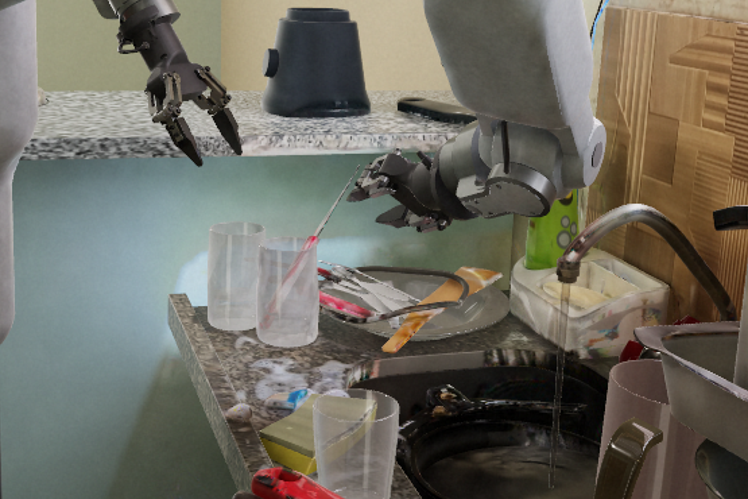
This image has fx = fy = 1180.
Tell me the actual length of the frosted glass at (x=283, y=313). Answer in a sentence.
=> It's about 0.13 m long.
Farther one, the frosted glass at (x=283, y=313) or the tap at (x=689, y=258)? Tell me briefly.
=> The frosted glass.
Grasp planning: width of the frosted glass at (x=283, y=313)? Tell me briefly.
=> Around 0.07 m, I'd say.
